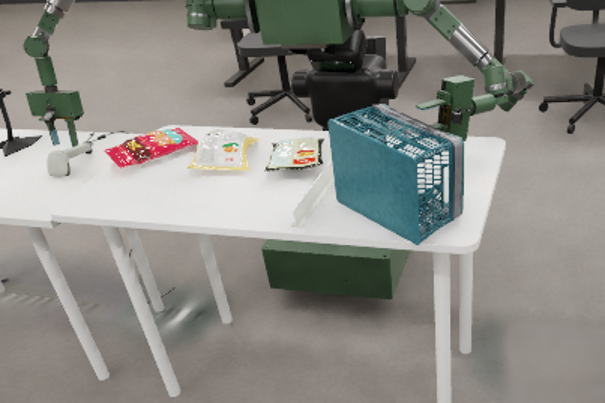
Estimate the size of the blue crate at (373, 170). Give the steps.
Real size ≈ 34.6 cm
Edges: (330, 143), (463, 202)
Apparent size = √((463 - 330)² + (202 - 143)²) = 145 px
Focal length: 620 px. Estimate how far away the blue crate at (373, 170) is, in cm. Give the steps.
Depth = focal length × real size / apparent size = 620 × 34.6 / 145 = 147.9 cm
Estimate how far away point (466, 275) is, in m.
1.978
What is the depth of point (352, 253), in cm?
229.5
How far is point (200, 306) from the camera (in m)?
2.522
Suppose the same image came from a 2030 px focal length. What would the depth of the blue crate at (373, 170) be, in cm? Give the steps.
Depth = focal length × real size / apparent size = 2030 × 34.6 / 145 = 484.4 cm
